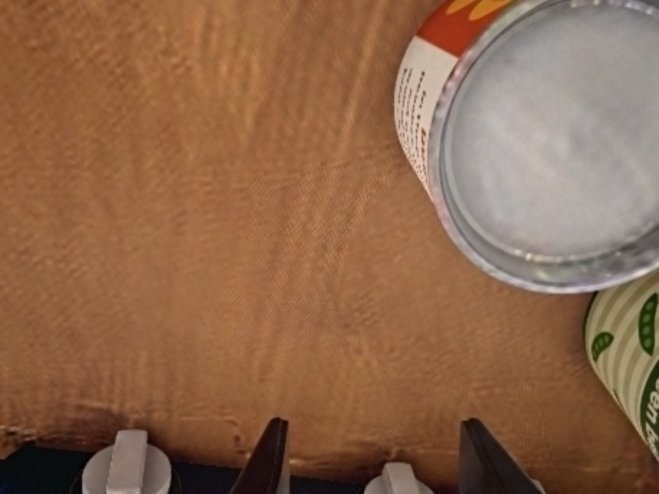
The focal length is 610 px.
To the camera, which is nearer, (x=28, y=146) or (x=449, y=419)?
(x=28, y=146)

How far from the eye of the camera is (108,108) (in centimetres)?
17.2

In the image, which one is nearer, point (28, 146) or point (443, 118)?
point (443, 118)

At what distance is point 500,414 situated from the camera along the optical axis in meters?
0.22

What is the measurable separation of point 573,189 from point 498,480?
0.248 ft

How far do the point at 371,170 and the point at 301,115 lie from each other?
0.03 m

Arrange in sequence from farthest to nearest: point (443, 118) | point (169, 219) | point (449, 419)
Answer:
1. point (449, 419)
2. point (169, 219)
3. point (443, 118)

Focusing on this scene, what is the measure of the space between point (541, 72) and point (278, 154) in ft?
0.27

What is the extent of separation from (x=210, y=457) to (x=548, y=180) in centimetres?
15.9

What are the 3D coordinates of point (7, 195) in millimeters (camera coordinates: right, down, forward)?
(-95, -15, 181)

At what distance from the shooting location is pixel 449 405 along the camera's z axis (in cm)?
22.0

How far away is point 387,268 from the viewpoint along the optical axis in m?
0.20

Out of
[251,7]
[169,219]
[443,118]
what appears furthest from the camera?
[169,219]

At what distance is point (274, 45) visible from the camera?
0.17m

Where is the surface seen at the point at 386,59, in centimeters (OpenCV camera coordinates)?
(1.6, -5.2, 16.9)

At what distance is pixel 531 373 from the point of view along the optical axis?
0.22 metres

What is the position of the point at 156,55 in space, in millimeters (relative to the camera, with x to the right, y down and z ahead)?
(-47, -52, 166)

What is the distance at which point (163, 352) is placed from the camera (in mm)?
206

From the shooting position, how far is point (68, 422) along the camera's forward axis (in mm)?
216

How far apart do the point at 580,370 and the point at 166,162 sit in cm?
15.6

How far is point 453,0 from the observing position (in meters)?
0.15

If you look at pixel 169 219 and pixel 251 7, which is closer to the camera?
pixel 251 7

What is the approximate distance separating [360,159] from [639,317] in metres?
0.09
